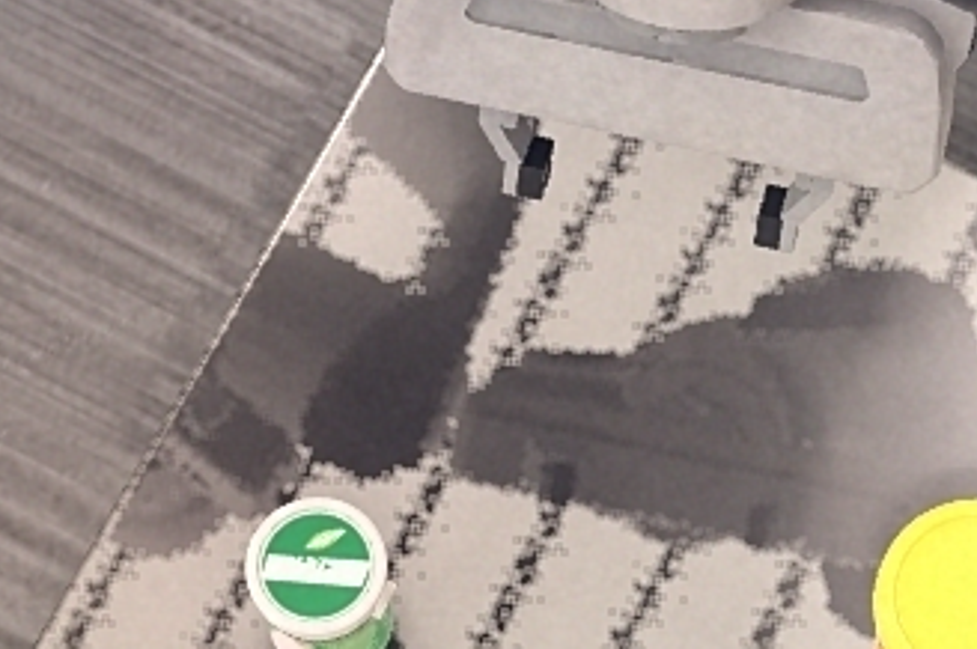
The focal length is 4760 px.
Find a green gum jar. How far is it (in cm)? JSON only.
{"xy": [311, 590], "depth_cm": 177.2}
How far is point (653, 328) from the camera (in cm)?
190.3
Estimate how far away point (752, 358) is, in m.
1.898
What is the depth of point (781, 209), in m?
1.703
